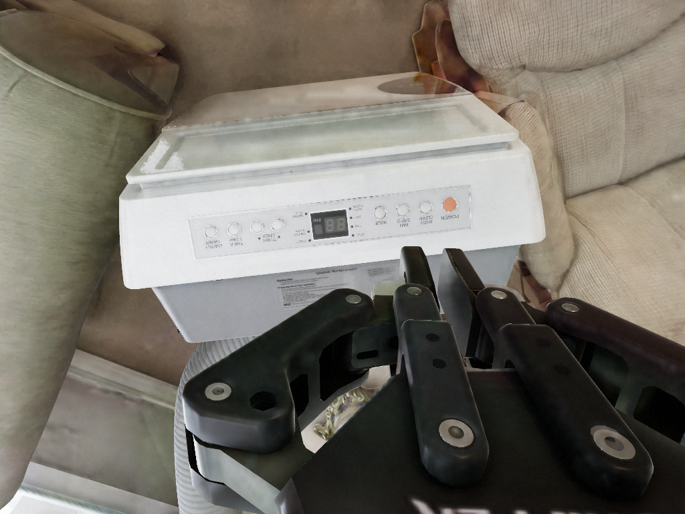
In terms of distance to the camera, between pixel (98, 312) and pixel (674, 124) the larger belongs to pixel (98, 312).
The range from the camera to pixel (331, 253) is 47.6 centimetres.
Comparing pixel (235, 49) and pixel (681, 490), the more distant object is pixel (235, 49).
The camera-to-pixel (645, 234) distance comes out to 78.5 centimetres.
